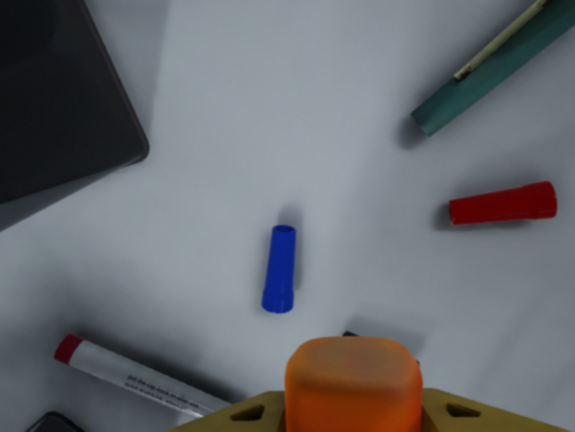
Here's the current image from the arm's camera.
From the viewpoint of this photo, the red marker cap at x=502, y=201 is 15 cm away.
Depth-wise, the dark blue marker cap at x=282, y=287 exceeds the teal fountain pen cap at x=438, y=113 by 3 cm.
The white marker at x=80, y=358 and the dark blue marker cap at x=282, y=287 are 11 cm apart.
